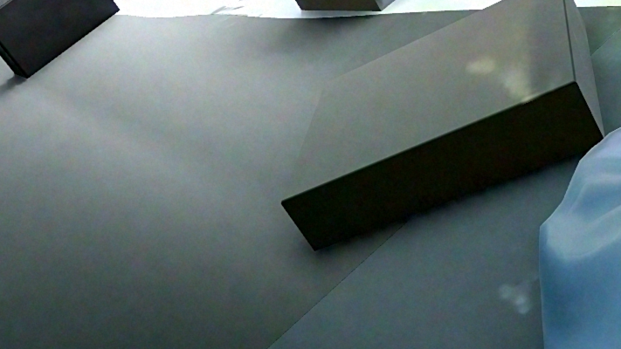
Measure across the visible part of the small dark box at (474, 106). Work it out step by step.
Physical size ≈ 13.8 cm
Opposite edges: (283, 194), (590, 53)
Size in pixels = √((590 − 283)² + (194 − 53)²) = 338 px
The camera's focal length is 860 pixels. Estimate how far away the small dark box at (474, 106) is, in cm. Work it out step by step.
Depth = focal length × physical size ÷ size in pixels = 860 × 13.8 ÷ 338 = 35.1 cm
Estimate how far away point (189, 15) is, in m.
0.956
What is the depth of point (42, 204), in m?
0.675
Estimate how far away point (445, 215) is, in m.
0.345
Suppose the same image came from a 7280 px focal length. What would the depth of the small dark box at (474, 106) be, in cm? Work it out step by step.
Depth = focal length × physical size ÷ size in pixels = 7280 × 13.8 ÷ 338 = 297.2 cm
